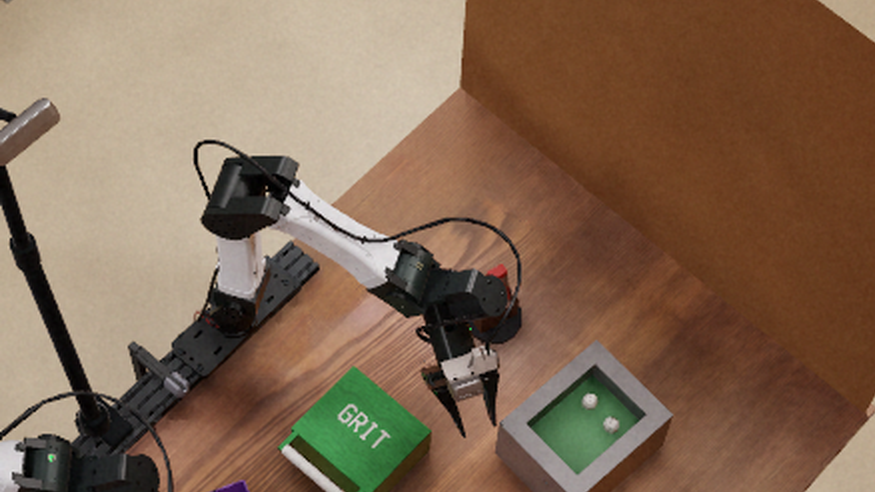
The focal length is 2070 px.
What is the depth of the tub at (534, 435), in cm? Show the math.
Real span ≈ 22.0 cm
Edges: (525, 483), (639, 382)
Span in pixels = √((639 − 525)² + (483 − 382)²) = 152 px
Depth = focal length × real span ÷ span in pixels = 2070 × 22.0 ÷ 152 = 299.6 cm
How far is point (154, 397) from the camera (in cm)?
298.8
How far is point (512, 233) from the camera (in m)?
3.165
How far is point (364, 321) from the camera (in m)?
3.084
